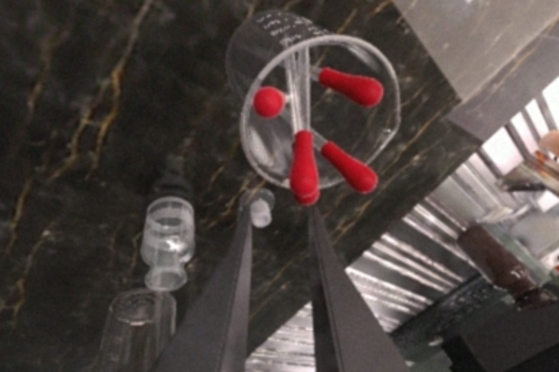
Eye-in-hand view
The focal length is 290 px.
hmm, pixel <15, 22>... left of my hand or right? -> left
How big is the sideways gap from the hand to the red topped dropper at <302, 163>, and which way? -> right 11 millimeters
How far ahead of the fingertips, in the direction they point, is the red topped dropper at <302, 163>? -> 20 millimeters
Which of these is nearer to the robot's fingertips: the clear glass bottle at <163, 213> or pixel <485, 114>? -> the clear glass bottle at <163, 213>
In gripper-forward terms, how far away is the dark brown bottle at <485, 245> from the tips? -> 173 millimeters
